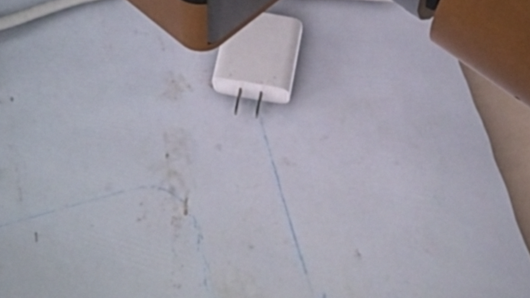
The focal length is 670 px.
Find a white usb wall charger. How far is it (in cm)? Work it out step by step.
Pixel: (267, 62)
Edges: (217, 57), (294, 71)
Apparent size = sqrt((294 - 217)**2 + (71 - 57)**2) = 78 px
Real size ~ 4.7 cm
Depth = focal length * real size / apparent size = 670 * 4.7 / 78 = 40.4 cm
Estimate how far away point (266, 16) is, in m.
0.408
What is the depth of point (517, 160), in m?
0.423
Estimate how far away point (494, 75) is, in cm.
14.6
